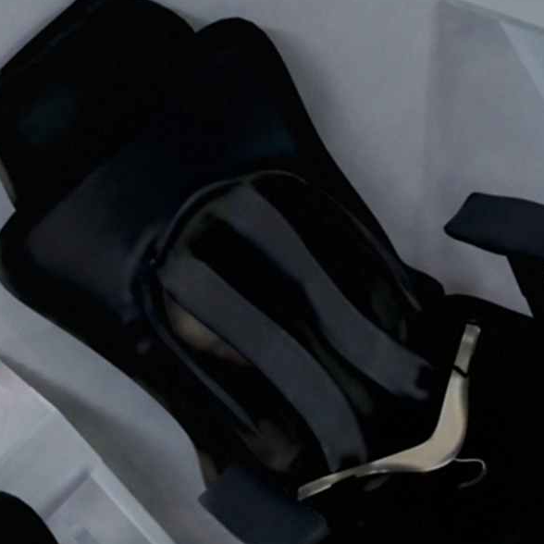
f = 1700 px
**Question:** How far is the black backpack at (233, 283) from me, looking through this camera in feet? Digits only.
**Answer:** 7.7

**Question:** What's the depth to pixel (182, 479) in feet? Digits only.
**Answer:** 8.9

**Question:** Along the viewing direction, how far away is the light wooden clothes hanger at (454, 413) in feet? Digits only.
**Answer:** 7.9

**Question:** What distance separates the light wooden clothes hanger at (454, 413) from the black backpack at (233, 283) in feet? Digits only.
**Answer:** 1.2

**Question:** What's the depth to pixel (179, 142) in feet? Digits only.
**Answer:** 8.0

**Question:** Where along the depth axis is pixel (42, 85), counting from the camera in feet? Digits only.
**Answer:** 7.6

